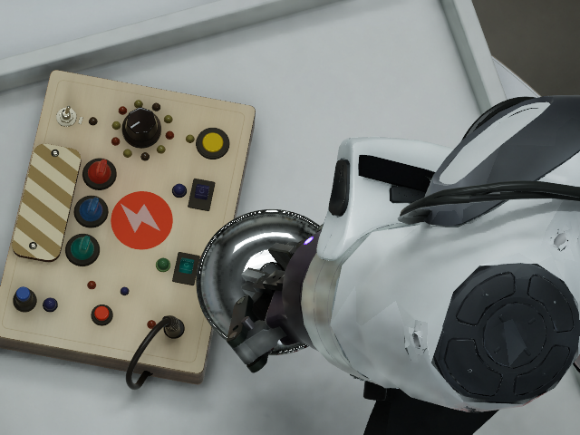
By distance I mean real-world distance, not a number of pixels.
d(pixel (x=206, y=431), pixel (x=439, y=131)) ... 0.3 m
the black cable plug at (x=172, y=331) observed depth ... 1.5 m
pixel (x=206, y=431) camera distance ... 1.5 m
deeper object, pixel (x=50, y=154) vs pixel (x=530, y=361) ... Pixel (x=50, y=154)
shallower of pixel (x=439, y=131) and pixel (x=551, y=204) ... Pixel (x=551, y=204)
3D distance between pixel (x=118, y=38) and the black cable plug at (x=172, y=331) ... 0.2 m
pixel (x=72, y=82) depth estimate ... 1.5 m
estimated 3D distance, pixel (x=72, y=82) to pixel (x=551, y=204) ... 0.5 m
